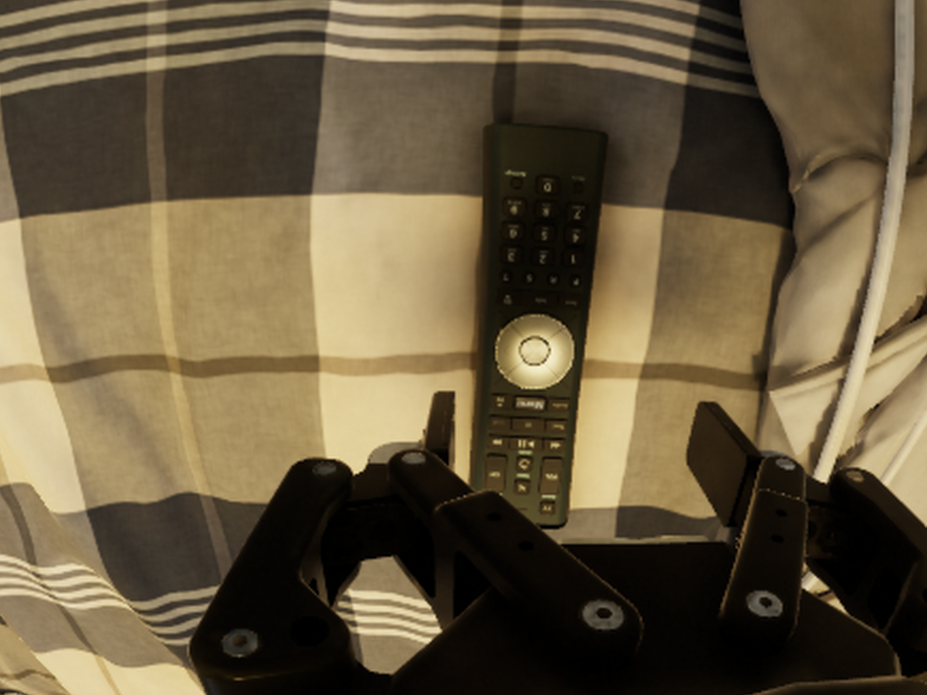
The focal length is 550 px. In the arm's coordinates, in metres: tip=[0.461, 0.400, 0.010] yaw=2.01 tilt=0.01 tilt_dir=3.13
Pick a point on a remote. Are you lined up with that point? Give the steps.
Remote: at (538, 277)
Going straight down, the gripper lands at: (548, 342)
Offset right in the picture ~ -0.006 m
Offset up in the picture ~ 0.028 m
Picture right, in the arm's axes = (cos(yaw), sin(yaw)) = (cos(2.01), sin(2.01)) = (-0.425, 0.905)
Picture up, in the arm's axes = (-sin(yaw), cos(yaw)) = (-0.905, -0.425)
Move = offset right * picture right + offset up * picture up = -0.006 * (-0.425, 0.905) + 0.028 * (-0.905, -0.425) = (-0.023, -0.017) m
Target = tip + move = (0.461, 0.400) + (-0.023, -0.017) = (0.438, 0.383) m
Length of the move = sqrt((-0.023)**2 + (-0.017)**2) = 0.029 m
Lined up (within 0.02 m)? 0.029 >= 0.02, so no
